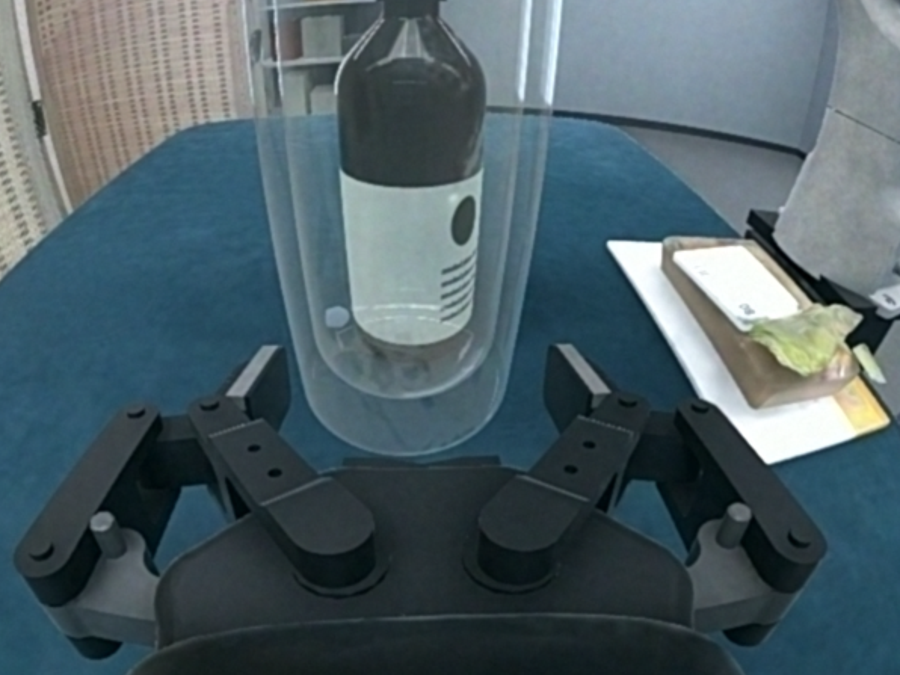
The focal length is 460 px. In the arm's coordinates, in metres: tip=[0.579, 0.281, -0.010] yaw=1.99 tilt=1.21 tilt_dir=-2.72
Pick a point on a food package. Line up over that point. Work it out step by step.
Food package: pixel (763, 322)
Where the gripper would land: (417, 374)
Offset right in the picture: about 0.193 m
Offset up in the picture: about 0.045 m
Picture right, in the arm's axes = (cos(yaw), sin(yaw)) = (cos(1.99), sin(1.99)) = (-0.407, 0.913)
Picture up, in the arm's axes = (-sin(yaw), cos(yaw)) = (-0.913, -0.407)
Move = offset right * picture right + offset up * picture up = 0.193 * (-0.407, 0.913) + 0.045 * (-0.913, -0.407) = (-0.120, 0.158) m
Target = tip + move = (0.579, 0.281) + (-0.120, 0.158) = (0.459, 0.439) m
Length of the move = sqrt((-0.120)^2 + 0.158^2) = 0.198 m
Lined up to begin with (within 0.02 m)? 0.198 >= 0.02, so no
